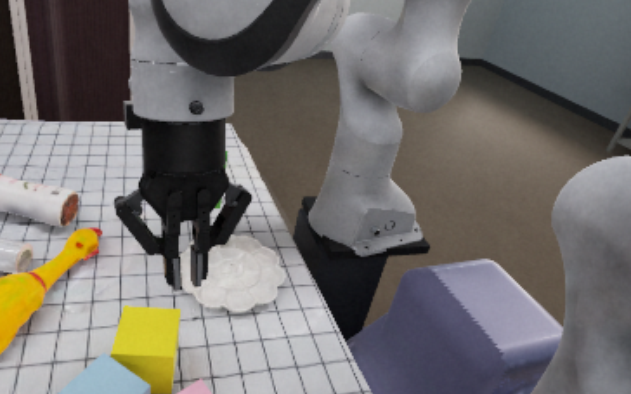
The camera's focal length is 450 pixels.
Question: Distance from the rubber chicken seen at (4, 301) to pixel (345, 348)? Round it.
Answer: 18 inches

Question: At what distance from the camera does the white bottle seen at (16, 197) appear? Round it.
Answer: 28 inches

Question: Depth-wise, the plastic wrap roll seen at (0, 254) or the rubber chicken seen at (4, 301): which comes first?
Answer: the rubber chicken

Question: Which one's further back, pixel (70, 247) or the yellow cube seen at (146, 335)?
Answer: pixel (70, 247)

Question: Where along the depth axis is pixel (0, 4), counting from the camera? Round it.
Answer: 43 inches

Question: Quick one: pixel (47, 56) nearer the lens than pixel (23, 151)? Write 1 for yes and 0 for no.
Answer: 0

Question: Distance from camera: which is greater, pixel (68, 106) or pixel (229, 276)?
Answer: pixel (68, 106)

